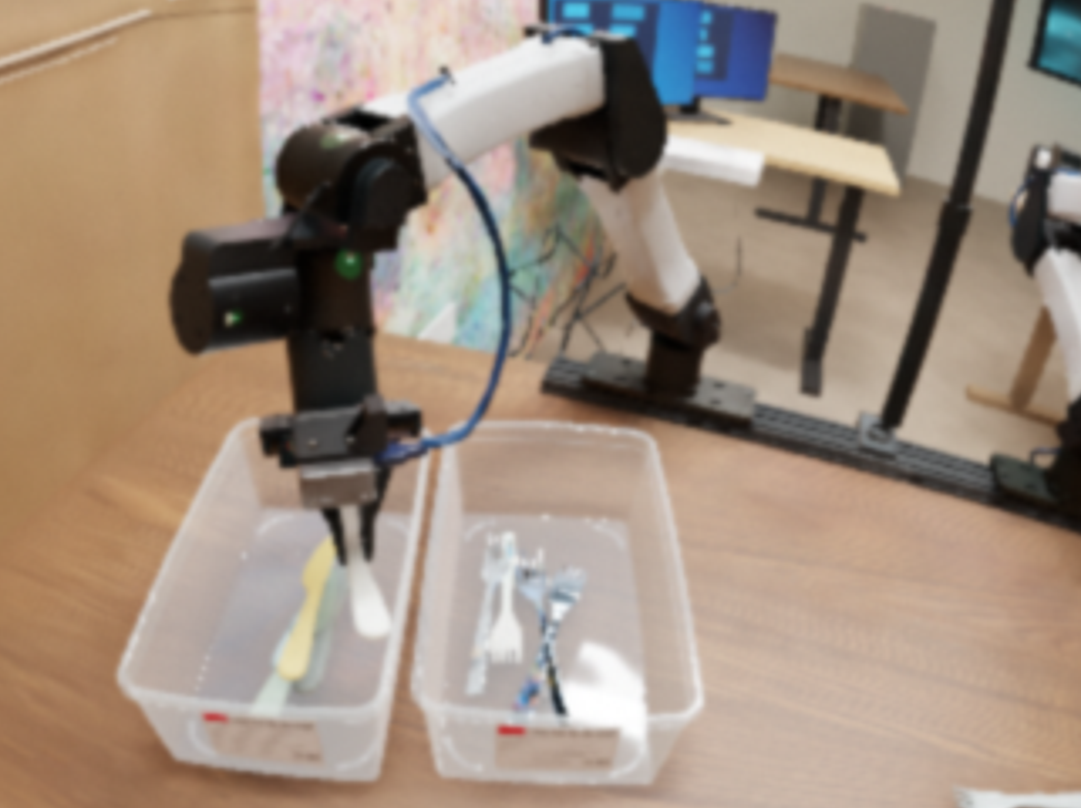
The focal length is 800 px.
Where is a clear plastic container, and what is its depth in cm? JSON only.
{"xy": [587, 503], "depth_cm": 75.0}
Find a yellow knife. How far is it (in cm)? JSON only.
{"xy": [294, 648], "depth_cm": 59.4}
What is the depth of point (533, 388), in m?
0.939
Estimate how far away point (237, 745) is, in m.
0.508
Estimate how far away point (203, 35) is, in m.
0.747
